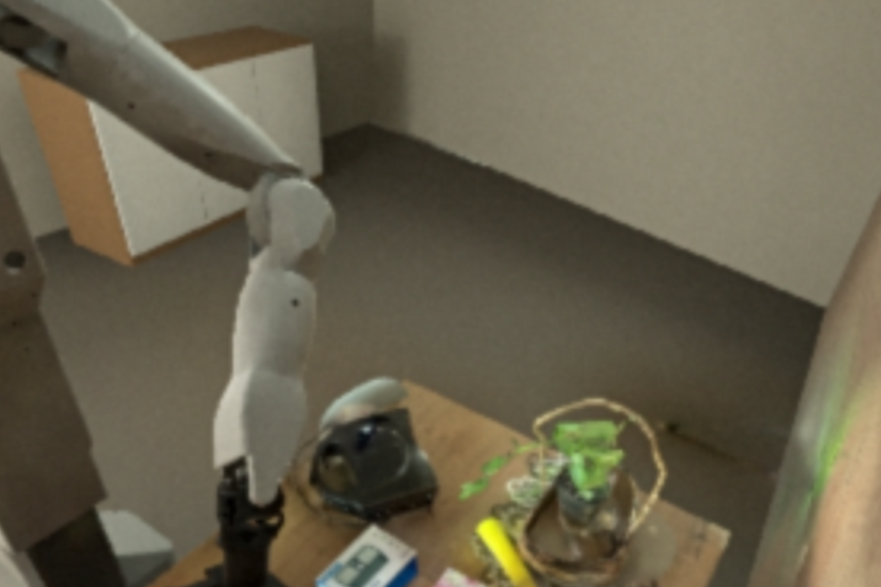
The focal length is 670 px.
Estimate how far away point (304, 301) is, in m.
0.943
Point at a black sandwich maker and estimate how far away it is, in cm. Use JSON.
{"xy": [391, 470], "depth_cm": 125.8}
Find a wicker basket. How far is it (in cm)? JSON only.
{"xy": [604, 550], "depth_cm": 124.9}
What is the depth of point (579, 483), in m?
1.193
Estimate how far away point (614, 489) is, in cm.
135.9
